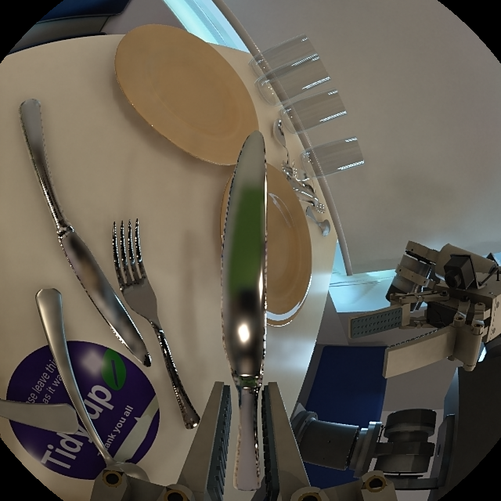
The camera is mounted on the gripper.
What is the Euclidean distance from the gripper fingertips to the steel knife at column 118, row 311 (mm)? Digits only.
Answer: 103
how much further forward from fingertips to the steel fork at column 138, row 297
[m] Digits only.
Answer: 0.06
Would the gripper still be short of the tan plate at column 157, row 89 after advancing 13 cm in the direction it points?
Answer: no
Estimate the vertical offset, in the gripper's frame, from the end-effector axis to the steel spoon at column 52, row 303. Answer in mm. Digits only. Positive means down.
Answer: -39
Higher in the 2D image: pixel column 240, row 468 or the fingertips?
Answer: the fingertips
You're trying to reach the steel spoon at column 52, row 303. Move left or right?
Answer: left
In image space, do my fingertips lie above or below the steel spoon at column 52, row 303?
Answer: below
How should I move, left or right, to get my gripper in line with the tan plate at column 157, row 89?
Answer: left
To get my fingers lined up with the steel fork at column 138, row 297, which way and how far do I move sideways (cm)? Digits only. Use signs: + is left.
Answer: 8
